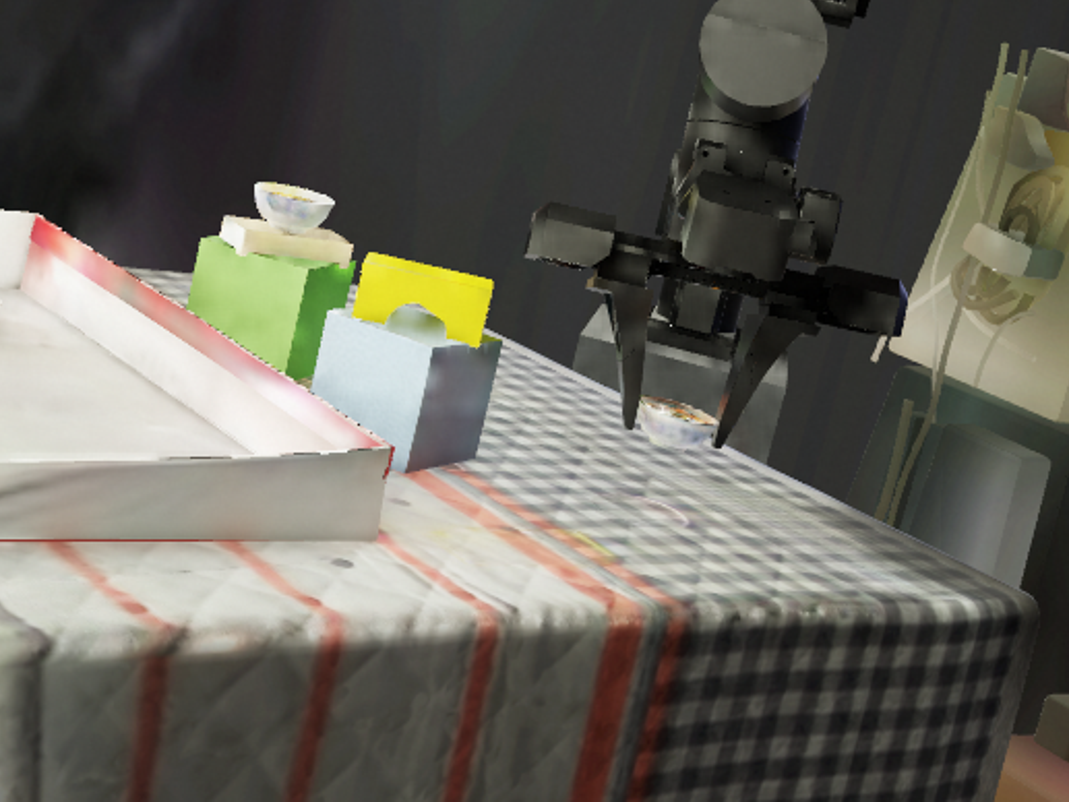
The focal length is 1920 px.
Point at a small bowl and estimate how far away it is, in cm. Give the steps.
Position in the image: (660, 416)
Edges: (637, 413), (708, 437)
Apparent size = √((708 - 637)² + (437 - 413)²) = 75 px
True size ≈ 3.7 cm
Depth = focal length × true size / apparent size = 1920 × 3.7 / 75 = 94.7 cm
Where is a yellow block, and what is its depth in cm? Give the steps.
Position in the image: (381, 271)
Edges: (357, 284), (486, 314)
Apparent size = √((486 - 357)² + (314 - 284)²) = 132 px
True size ≈ 5.9 cm
Depth = focal length × true size / apparent size = 1920 × 5.9 / 132 = 85.8 cm
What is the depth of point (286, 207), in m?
0.955
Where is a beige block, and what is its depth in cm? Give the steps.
Position in the image: (307, 244)
Edges: (221, 233), (351, 251)
Apparent size = √((351 - 221)² + (251 - 233)²) = 131 px
True size ≈ 6.6 cm
Depth = focal length × true size / apparent size = 1920 × 6.6 / 131 = 96.7 cm
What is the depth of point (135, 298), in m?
0.906
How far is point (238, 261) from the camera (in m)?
0.955
